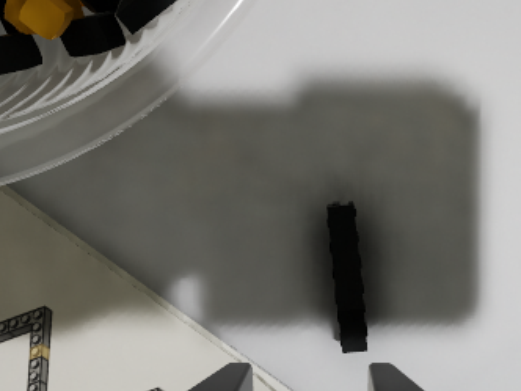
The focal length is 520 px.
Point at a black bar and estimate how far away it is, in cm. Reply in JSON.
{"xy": [347, 256], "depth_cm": 13.3}
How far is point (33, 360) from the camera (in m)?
0.147
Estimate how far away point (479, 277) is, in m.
0.146
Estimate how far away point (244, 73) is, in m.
0.140
